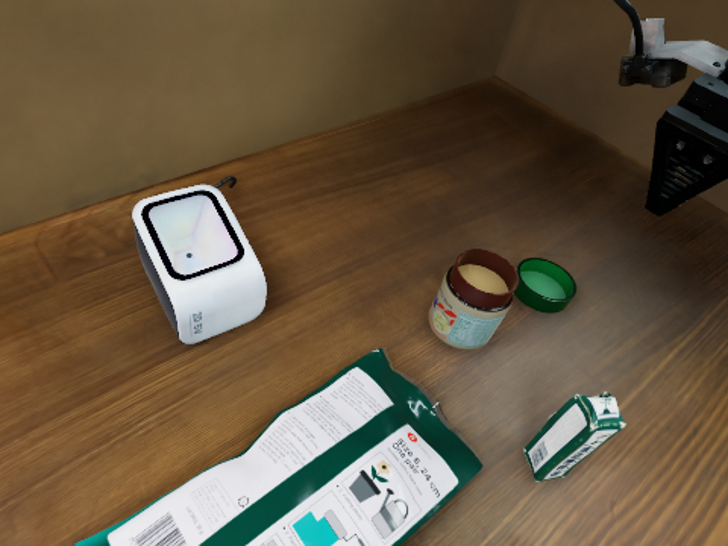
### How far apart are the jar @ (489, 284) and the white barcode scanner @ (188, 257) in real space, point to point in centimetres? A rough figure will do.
29

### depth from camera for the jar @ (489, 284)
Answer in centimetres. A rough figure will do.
51

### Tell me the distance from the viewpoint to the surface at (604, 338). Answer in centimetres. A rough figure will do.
59

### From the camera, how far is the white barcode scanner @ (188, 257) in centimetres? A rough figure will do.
49

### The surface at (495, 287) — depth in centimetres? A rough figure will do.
51

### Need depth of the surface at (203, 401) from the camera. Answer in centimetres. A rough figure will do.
44

